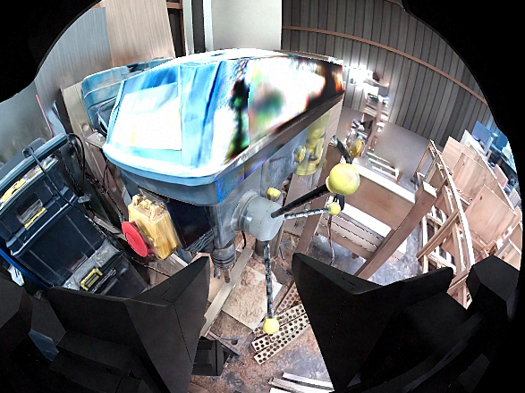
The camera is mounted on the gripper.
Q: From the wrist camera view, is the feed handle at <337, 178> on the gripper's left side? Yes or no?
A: No
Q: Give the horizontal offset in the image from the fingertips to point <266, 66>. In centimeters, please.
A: Roughly 1.6 centimeters to the right.
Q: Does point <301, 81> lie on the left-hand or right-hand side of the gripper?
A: Easy: right.
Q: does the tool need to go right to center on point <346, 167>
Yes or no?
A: Yes
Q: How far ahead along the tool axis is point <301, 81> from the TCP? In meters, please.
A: 0.122 meters along the approach axis.
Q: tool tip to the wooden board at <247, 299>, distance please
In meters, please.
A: Roughly 0.429 meters.
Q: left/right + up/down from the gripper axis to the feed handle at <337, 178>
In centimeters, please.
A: You'd move 6.7 centimeters to the right and 4.5 centimeters up.
